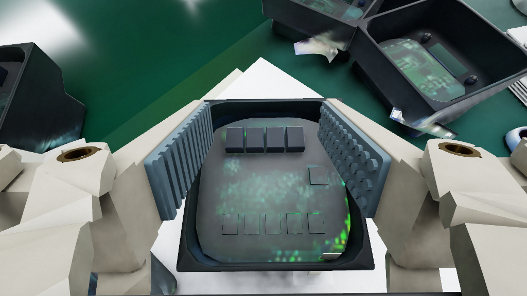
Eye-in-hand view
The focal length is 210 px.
to point at the spot at pixel (206, 19) how must the gripper move in left right and up down
Approximately 64 mm left and 58 mm up.
The spot at pixel (58, 73): still ahead of the fingertips after they advance 30 mm in the direction they face? Yes or no?
Yes
how far forward along the tool axis is the spot at pixel (206, 19) relative to the finger tips
179 mm in the pointing direction.
